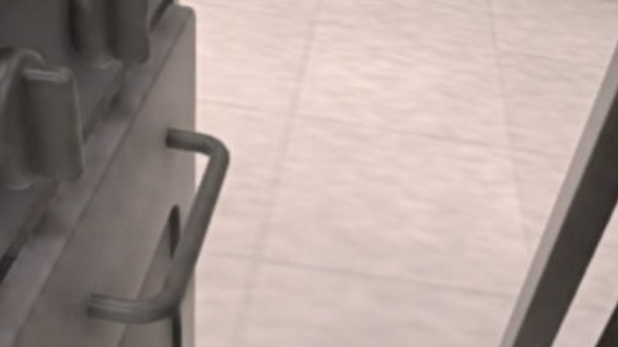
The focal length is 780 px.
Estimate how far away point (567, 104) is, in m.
1.193
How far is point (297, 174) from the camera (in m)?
0.961
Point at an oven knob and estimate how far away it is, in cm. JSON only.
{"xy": [42, 136], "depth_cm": 20.0}
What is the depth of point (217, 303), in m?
0.778
